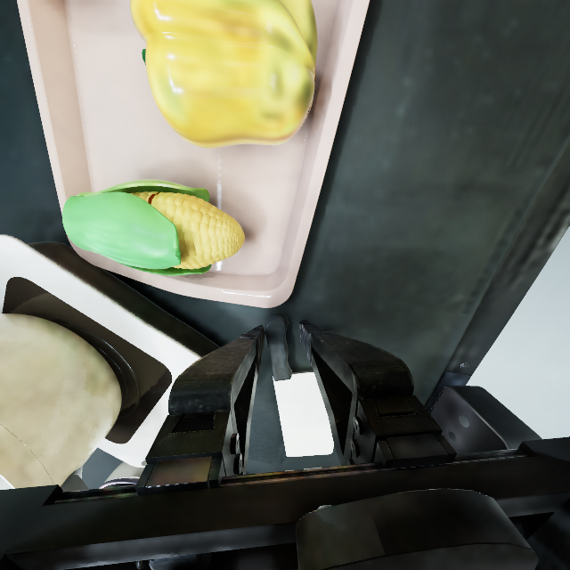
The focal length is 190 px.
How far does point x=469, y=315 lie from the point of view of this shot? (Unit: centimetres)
12.6 cm
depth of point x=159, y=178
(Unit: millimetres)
116 mm
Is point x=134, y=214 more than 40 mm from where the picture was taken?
Yes
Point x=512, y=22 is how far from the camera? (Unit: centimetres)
8.1 cm
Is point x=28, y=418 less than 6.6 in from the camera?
Yes
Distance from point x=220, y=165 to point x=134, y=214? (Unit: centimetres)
5.4 cm
